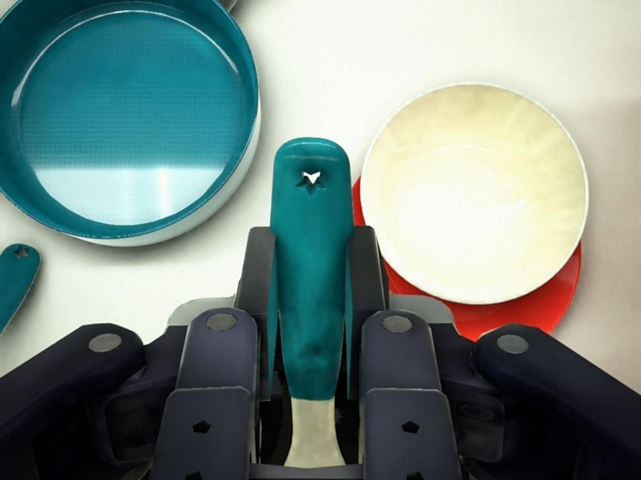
depth reading for pixel 374,42: 12.1 inches
the cream bowl seen at 432,192 z-depth: 11.4 inches
depth to pixel 102,439: 4.7 inches
Euclidean the cream bowl seen at 432,192–pixel 563,367: 7.2 inches
camera range to pixel 419,160: 11.3 inches
Distance (pixel 415,276, pixel 583,420): 6.3 inches
distance from pixel 102,439 to pixel 419,160: 7.8 inches
pixel 598,312 camera depth: 11.4 inches
